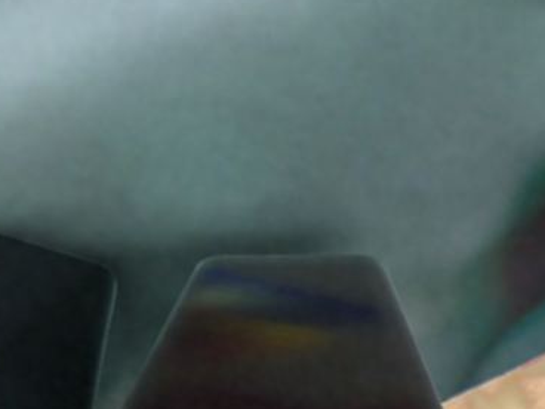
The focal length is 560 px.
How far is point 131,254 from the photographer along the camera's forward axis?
18.7 cm

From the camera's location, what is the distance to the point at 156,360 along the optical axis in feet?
0.322

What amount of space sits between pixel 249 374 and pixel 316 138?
10.2 centimetres

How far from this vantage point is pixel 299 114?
176 mm

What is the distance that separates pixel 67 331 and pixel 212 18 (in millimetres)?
98

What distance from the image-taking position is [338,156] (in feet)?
0.600

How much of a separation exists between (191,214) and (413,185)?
0.076 metres

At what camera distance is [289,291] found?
12.9 centimetres

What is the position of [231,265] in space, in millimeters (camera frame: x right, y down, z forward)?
(-11, 16, 148)

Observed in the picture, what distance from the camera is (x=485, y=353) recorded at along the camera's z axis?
22.7cm

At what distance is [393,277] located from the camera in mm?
204

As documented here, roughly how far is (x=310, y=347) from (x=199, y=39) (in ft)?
0.333

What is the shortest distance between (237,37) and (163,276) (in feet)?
0.275

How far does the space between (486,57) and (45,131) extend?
0.145m

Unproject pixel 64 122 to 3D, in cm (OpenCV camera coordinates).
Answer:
(-6.5, -2.6, 16.6)

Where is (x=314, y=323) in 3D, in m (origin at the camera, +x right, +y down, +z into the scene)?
(0.008, 0.024, 0.111)

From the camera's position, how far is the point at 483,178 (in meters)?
0.193

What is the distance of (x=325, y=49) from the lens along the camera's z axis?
0.169 m
